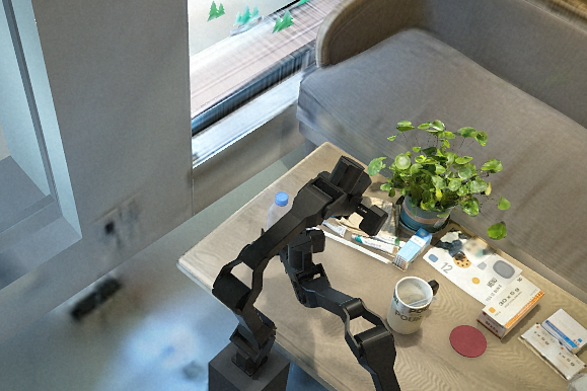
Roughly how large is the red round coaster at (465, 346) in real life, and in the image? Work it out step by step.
Real size ≈ 8.9 cm
Edge pixels: (451, 333), (485, 350)
Size in the image = √((485 - 451)² + (350 - 333)²) = 38 px
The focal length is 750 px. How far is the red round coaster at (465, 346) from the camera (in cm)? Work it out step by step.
Distance from the camera = focal length × real size / size in the image = 750 × 8.9 / 38 = 175.7 cm
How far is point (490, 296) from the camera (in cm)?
195.1
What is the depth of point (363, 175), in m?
1.646
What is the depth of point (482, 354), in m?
1.839
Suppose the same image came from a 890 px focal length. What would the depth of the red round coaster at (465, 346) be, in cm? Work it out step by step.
Distance from the camera = focal length × real size / size in the image = 890 × 8.9 / 38 = 208.4 cm
